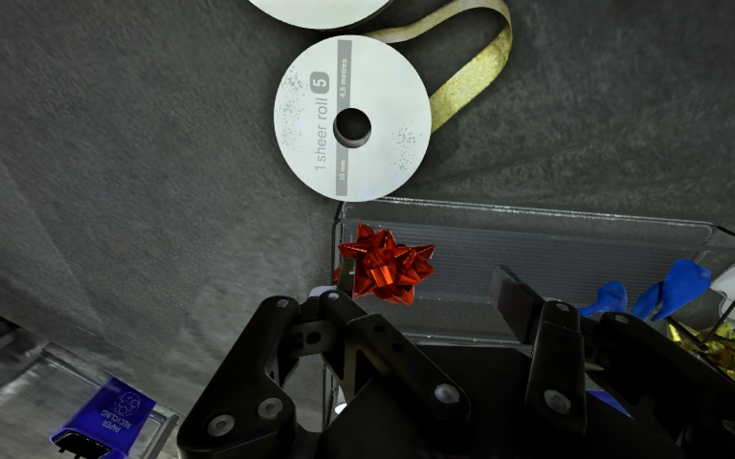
Input: Which of the red bow seen at (405, 270) and the white spool seen at (384, 76) is at the front, depth-wise?
Output: Looking at the red bow seen at (405, 270) and the white spool seen at (384, 76), the camera sits closer to the white spool.
Input: Does the gap between the lens and the point at (101, 58) exceed 30 centimeters?
Output: No.
Input: Is the point at (459, 405) further back in the scene than the point at (311, 306)?
Output: No.
Input: delta depth the point at (55, 10) vs the point at (587, 436) (centimetres)?
Output: The point at (55, 10) is more remote from the camera than the point at (587, 436) by 8.3 centimeters.
Input: Judging from the image, how far is the red bow seen at (405, 270) from the white spool seen at (384, 76) (centimetres)?
Output: The actual distance between the red bow seen at (405, 270) and the white spool seen at (384, 76) is close to 10.8 centimeters.
Input: Work out how far the point at (613, 136) is from the camera's viewpoint. I need it in centimetres.
Output: The z-distance from the camera to the point at (613, 136) is 16.9 centimeters.
Input: distance from camera to the point at (220, 114) (centimetres)?
Output: The point at (220, 114) is at a depth of 17.1 centimeters.
